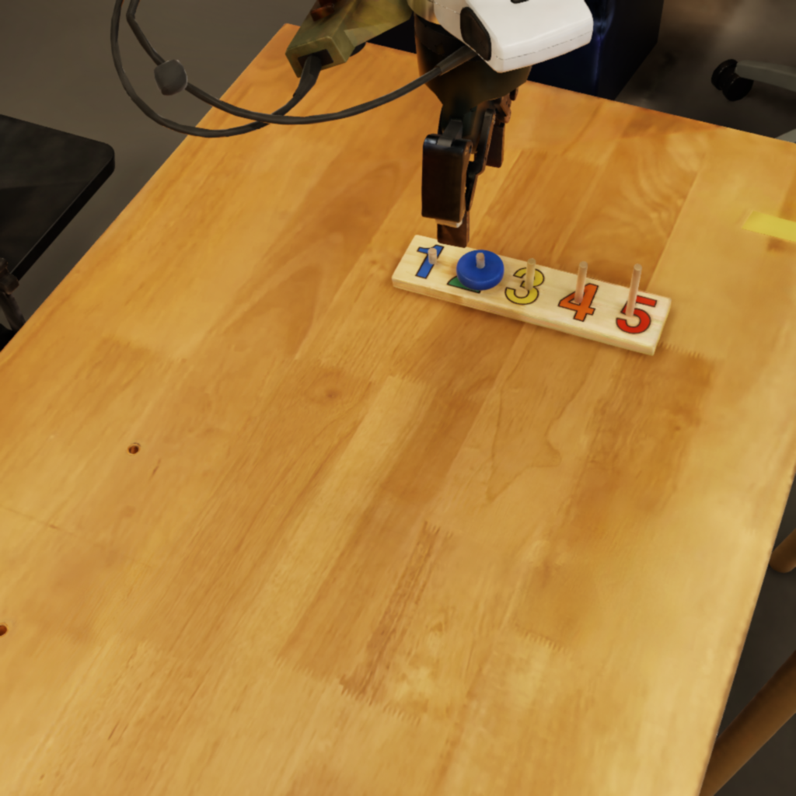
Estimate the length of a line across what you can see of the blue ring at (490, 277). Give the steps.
Physical size: about 3.8 cm
Edges: (456, 270), (504, 270)
Size in the image = 504 - 456 = 48 px
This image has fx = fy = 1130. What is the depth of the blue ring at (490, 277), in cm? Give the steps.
Distance from the camera = focal length * physical size / size in the image = 1130 * 3.8 / 48 = 89.5 cm
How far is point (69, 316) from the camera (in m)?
0.919
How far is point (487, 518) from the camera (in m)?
0.782
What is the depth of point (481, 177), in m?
0.999
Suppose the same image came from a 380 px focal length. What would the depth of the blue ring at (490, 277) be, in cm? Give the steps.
Distance from the camera = focal length * physical size / size in the image = 380 * 3.8 / 48 = 30.1 cm
